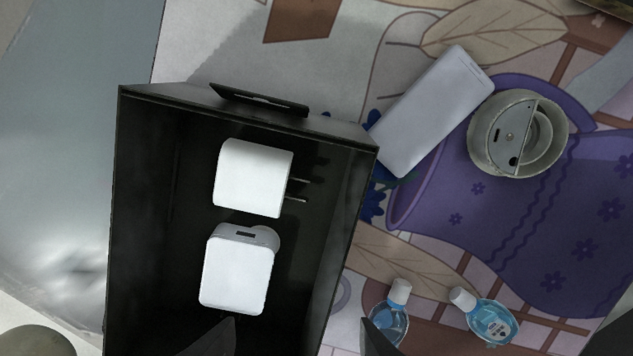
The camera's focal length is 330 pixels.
Comparing the round cream gadget seen at [491, 126] with the blue eye drop bottle seen at [502, 323], the object at greater depth is the blue eye drop bottle.
From the viewpoint, the point at [594, 211] is farther than the point at [480, 90] by approximately 3 cm.
Looking through the camera, the white slim block seen at [429, 115] is about 21 cm away.
